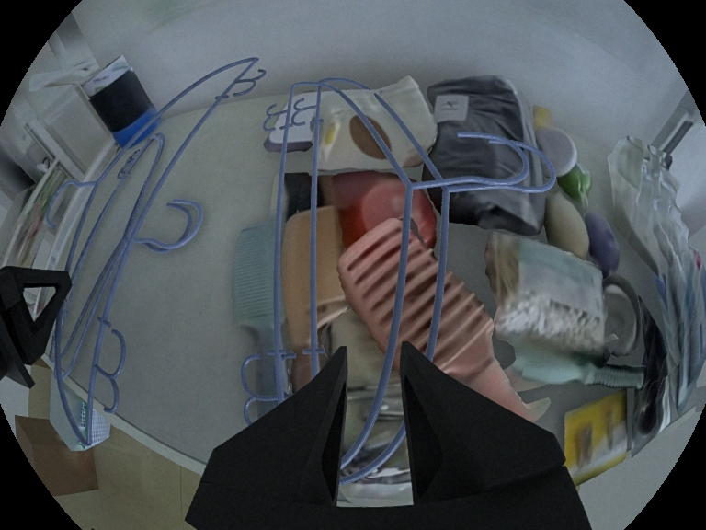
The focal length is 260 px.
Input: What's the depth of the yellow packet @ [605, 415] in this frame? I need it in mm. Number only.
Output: 133
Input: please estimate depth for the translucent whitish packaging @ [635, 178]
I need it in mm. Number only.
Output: 202
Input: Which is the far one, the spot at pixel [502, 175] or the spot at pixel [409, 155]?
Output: spot at pixel [409, 155]
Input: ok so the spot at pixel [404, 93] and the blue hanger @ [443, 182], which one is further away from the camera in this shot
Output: spot at pixel [404, 93]
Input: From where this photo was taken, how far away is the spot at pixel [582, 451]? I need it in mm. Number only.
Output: 124
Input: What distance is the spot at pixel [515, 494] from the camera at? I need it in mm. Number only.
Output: 25
